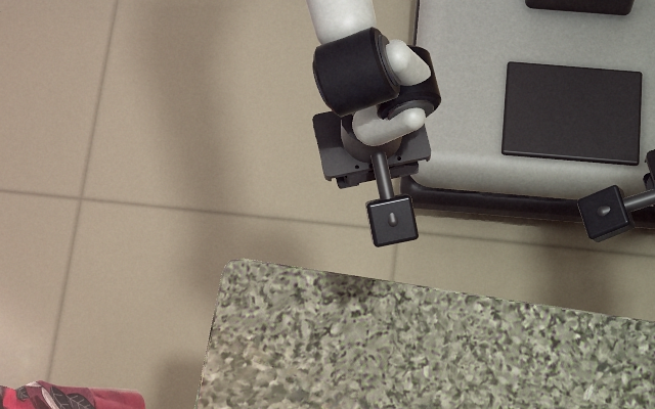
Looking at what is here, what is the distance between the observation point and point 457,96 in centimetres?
237.2

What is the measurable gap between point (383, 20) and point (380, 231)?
48.20 inches

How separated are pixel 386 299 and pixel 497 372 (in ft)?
0.466

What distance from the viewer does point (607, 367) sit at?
5.524 ft

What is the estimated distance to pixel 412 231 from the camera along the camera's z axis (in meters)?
1.461

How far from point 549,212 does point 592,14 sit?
30.4cm

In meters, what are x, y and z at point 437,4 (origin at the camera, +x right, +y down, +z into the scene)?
(0.167, -0.303, 2.429)

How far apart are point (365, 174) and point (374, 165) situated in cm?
3.4

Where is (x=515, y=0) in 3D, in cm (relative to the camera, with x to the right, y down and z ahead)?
(28.4, -30.9, 242.5)

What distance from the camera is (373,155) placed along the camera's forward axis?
1.469 m

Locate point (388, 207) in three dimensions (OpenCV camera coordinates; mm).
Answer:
(55, 2, 1457)

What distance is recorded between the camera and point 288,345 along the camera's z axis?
66.99 inches

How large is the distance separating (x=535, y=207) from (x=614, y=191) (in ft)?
3.019

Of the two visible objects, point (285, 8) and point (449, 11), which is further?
point (285, 8)

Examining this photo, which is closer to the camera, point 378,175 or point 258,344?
point 378,175

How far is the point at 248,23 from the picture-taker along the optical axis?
8.671 ft

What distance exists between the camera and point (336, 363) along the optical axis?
5.555 feet

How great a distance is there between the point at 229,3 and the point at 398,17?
28.1 cm

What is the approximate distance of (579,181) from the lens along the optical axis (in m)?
2.333

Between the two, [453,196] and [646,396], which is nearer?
[646,396]

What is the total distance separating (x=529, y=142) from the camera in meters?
2.336

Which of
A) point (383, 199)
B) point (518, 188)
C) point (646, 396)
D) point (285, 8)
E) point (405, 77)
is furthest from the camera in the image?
point (285, 8)

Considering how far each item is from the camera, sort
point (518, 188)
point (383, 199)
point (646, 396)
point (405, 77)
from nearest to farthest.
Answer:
point (405, 77)
point (383, 199)
point (646, 396)
point (518, 188)
